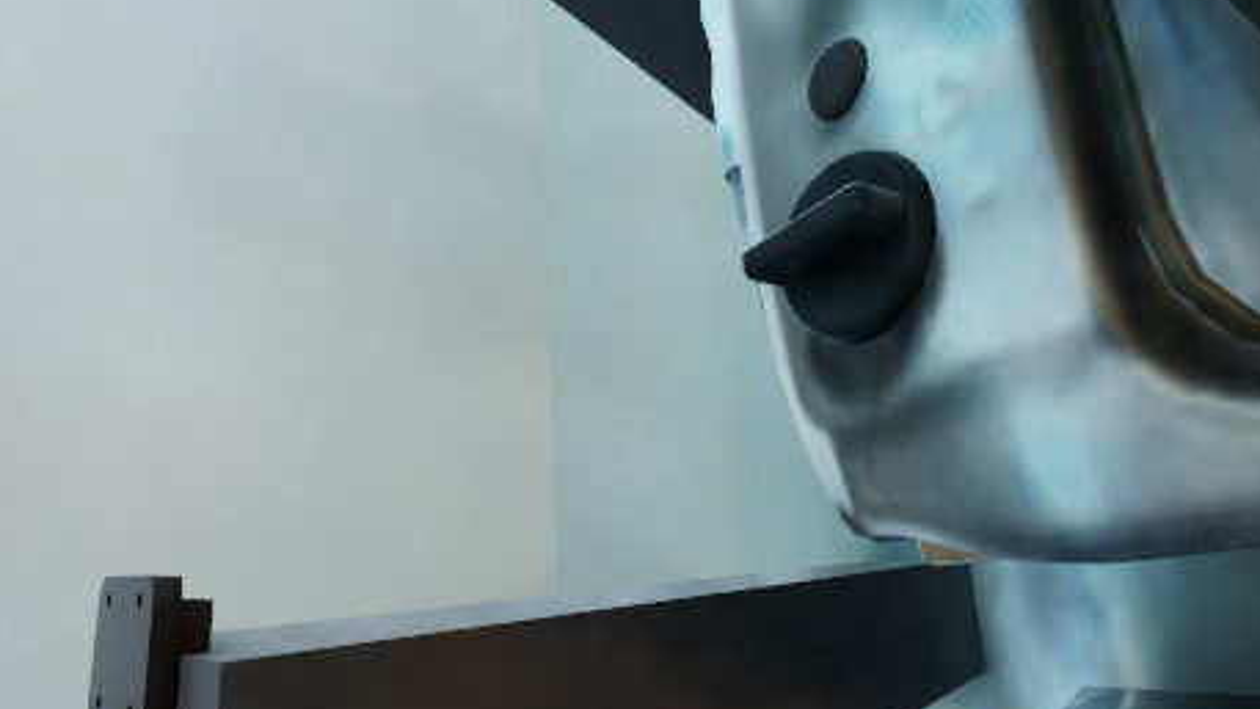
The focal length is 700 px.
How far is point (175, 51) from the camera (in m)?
1.026
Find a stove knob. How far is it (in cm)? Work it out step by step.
Position in the image: (853, 296)
Edge pixels: (794, 316), (923, 175)
Span in the image = sqrt((923 - 794)^2 + (316 - 175)^2) = 191 px
Real span ≈ 4.4 cm
Distance = focal length * real span / span in the image = 700 * 4.4 / 191 = 16.1 cm
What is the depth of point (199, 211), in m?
1.012
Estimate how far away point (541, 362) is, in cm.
148.6
